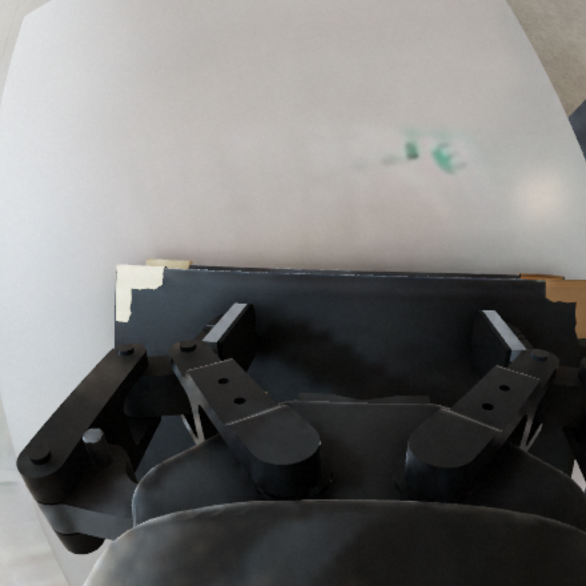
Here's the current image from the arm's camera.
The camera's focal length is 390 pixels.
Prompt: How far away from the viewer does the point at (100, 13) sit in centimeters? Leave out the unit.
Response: 23.7

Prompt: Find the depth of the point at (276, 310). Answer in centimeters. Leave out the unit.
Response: 15.8

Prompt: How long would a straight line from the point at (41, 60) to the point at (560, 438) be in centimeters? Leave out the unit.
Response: 42.9

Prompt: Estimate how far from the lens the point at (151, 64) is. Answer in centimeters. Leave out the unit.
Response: 22.1

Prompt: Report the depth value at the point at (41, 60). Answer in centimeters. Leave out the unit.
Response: 24.2

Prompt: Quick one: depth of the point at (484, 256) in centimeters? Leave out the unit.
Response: 17.9

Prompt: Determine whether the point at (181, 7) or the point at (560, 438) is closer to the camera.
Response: point at (560, 438)

